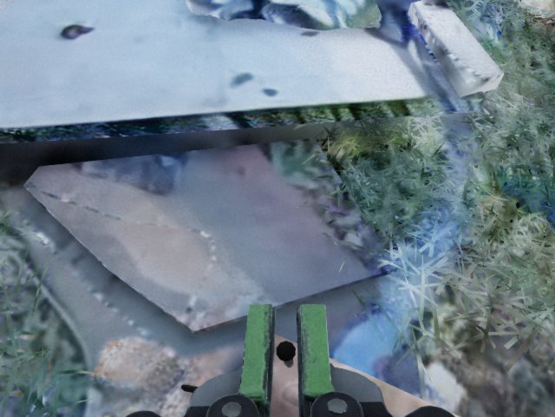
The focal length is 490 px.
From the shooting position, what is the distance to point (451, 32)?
316mm

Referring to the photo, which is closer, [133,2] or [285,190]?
[285,190]

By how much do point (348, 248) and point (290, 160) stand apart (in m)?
0.071

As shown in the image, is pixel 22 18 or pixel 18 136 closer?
pixel 18 136

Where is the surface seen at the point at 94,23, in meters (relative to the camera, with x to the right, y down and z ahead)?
(-0.123, -0.124, 0.332)

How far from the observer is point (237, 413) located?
0.360 feet

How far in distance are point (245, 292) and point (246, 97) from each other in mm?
113

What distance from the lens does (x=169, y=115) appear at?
28.1 centimetres

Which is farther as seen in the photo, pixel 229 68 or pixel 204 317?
pixel 229 68

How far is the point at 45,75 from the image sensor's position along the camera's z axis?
0.983 feet

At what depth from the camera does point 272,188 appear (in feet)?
1.006

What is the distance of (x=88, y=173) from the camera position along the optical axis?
31.2cm

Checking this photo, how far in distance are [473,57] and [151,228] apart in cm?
22.0

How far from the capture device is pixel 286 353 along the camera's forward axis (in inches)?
5.38

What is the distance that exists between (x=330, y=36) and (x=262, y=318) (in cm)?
23.5

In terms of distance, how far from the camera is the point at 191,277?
10.85 inches

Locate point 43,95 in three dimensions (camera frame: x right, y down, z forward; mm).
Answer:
(-136, -66, 289)
